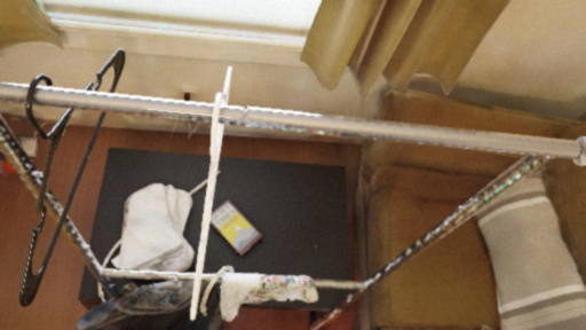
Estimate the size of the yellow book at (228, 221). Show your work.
Actual size ≈ 18.7 cm
Edges: (216, 208), (251, 246)
Size in pixels = sqrt((251 - 216)^2 + (246 - 208)^2) = 52 px
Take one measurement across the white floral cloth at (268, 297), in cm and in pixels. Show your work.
Actual size ≈ 26.5 cm
Edges: (221, 297), (317, 297)
Size in pixels = 317 - 221 = 96 px
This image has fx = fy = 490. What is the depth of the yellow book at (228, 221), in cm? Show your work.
Distance = focal length * actual size / size in pixels = 490 * 18.7 / 52 = 176.2 cm
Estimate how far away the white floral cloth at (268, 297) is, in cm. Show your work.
Distance = focal length * actual size / size in pixels = 490 * 26.5 / 96 = 135.3 cm
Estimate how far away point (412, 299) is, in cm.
172.0
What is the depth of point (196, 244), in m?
1.694
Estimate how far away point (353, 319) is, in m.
2.123
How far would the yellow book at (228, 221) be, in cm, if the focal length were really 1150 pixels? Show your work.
Distance = focal length * actual size / size in pixels = 1150 * 18.7 / 52 = 413.6 cm
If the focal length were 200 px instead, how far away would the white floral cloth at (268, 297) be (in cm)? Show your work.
Distance = focal length * actual size / size in pixels = 200 * 26.5 / 96 = 55.2 cm
